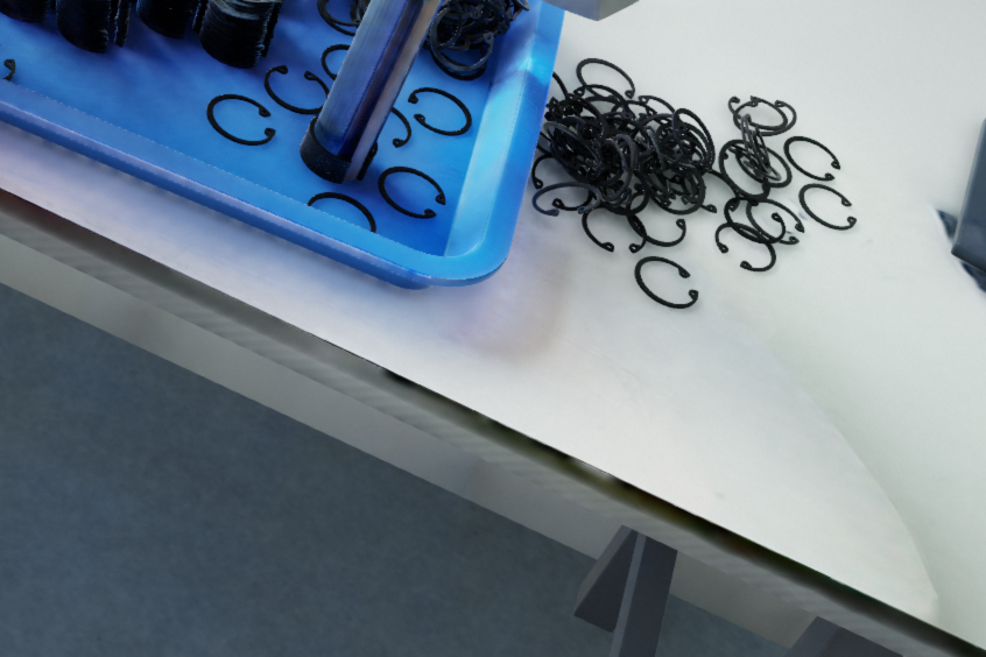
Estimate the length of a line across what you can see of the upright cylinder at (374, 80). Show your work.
Actual span ≈ 3.2 cm
Edge pixels: (341, 65), (399, 92)
Span in pixels = √((399 − 341)² + (92 − 65)²) = 64 px
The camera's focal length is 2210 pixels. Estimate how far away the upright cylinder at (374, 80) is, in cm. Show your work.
Depth = focal length × actual span ÷ span in pixels = 2210 × 3.2 ÷ 64 = 110.5 cm
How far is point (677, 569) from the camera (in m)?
2.035
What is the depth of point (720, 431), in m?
1.084
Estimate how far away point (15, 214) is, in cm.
102.3
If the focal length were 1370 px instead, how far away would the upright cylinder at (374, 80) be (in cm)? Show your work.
Depth = focal length × actual span ÷ span in pixels = 1370 × 3.2 ÷ 64 = 68.5 cm
